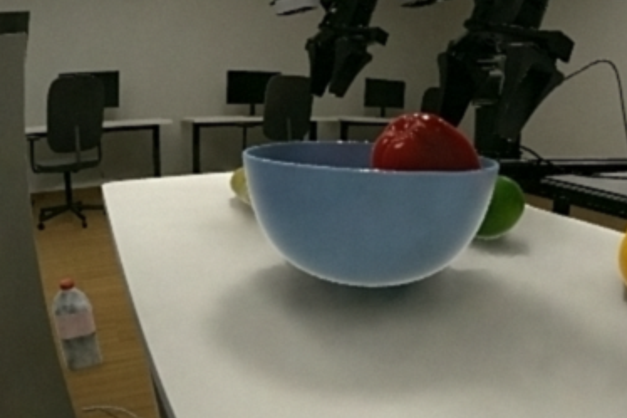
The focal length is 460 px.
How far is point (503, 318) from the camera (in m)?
0.307
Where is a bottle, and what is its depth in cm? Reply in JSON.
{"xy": [76, 308], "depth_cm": 129.2}
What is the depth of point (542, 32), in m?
0.325
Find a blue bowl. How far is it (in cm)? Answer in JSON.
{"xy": [381, 210], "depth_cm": 26.9}
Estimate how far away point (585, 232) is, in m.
0.547
